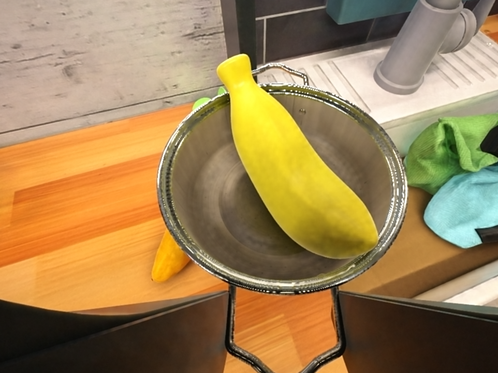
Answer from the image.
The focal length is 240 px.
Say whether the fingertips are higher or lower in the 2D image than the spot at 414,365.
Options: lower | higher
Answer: higher
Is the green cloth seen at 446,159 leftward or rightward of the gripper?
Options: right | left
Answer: right
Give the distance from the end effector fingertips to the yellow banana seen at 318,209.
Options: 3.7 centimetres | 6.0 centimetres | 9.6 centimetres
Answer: 3.7 centimetres
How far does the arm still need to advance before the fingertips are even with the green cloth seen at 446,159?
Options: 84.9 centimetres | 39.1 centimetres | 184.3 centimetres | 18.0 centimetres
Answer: 18.0 centimetres
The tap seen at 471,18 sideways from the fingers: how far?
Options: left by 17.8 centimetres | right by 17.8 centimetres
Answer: right by 17.8 centimetres
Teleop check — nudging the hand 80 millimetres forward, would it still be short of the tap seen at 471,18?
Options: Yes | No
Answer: Yes
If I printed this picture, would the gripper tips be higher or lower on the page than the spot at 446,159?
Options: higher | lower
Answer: lower
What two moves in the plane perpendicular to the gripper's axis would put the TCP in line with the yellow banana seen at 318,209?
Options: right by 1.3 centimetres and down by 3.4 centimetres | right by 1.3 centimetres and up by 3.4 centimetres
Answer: right by 1.3 centimetres and up by 3.4 centimetres
